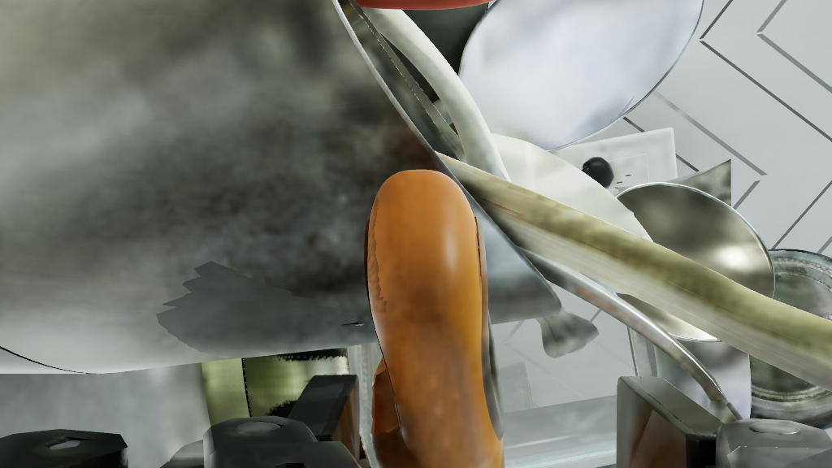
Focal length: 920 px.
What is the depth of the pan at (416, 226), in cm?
11.9
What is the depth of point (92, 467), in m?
0.088
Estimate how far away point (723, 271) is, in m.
0.364
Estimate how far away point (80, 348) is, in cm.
20.0
